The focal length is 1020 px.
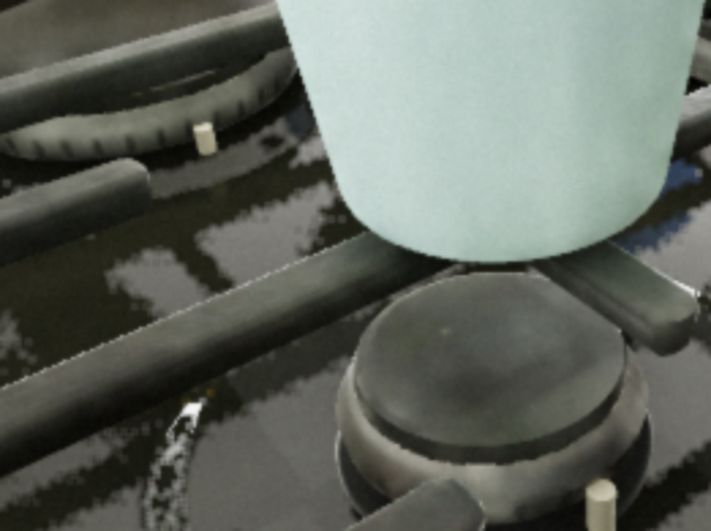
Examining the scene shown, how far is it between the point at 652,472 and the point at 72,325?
14.2cm

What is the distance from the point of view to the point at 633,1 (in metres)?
0.124

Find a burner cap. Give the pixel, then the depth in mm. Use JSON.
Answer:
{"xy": [538, 374], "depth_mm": 181}

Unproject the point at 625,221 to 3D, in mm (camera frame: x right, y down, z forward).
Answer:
(41, -7, 151)

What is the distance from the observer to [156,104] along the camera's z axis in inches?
12.04

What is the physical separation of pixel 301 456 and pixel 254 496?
0.49 inches

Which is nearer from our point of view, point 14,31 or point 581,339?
point 581,339

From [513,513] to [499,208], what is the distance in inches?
2.37

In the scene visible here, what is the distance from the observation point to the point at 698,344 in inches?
8.56

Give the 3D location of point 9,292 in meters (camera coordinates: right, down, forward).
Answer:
(-0.084, 0.007, 0.272)

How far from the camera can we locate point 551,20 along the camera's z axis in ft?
0.402

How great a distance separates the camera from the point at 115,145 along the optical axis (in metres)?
0.306

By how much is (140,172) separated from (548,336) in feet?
0.262

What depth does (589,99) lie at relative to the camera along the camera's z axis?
132 mm

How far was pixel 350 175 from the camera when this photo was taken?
0.156m

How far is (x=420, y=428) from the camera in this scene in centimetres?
17.6

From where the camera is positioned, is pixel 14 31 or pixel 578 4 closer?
pixel 578 4

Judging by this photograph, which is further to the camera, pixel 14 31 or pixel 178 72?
pixel 14 31
